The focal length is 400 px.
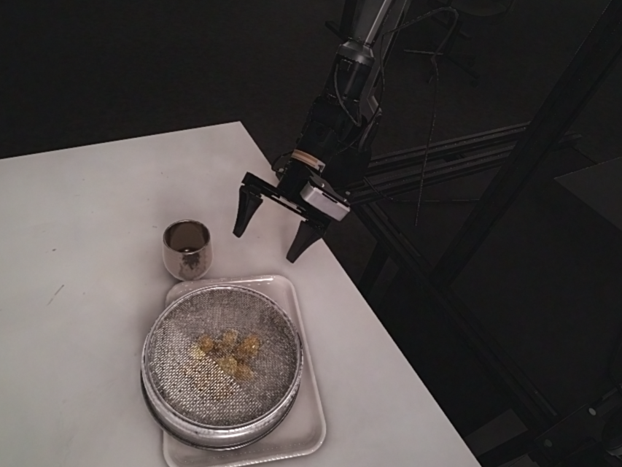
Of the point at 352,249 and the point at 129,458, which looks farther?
the point at 352,249

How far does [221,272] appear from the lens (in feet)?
2.07

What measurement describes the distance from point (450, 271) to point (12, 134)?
213.3cm

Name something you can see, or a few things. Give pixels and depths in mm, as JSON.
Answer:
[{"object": "silver cup", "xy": [187, 238], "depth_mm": 618}, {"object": "silver sieve", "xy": [263, 424], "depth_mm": 446}]

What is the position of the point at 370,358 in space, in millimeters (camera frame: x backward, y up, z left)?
(-577, -179, -84)

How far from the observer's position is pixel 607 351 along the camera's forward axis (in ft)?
2.26

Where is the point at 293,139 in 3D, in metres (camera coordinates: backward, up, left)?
(-2.214, 0.523, 0.101)

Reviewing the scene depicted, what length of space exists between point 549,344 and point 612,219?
12.85 inches

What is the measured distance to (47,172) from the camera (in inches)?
27.93

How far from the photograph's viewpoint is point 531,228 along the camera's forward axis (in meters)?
0.87

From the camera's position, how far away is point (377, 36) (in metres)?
0.57

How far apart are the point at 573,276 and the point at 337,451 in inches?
23.28

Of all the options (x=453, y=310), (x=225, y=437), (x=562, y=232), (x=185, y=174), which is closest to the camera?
(x=225, y=437)

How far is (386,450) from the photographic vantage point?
19.58 inches

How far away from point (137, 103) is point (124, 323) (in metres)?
2.00

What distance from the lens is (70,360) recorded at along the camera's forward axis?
19.52 inches

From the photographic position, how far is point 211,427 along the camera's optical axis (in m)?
0.42

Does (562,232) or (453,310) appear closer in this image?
(453,310)
